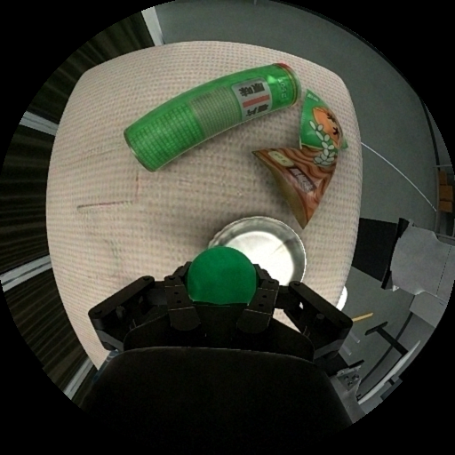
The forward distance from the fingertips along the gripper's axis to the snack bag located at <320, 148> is 1.5 centimetres.
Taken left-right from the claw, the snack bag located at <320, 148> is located 11.2 centimetres right.
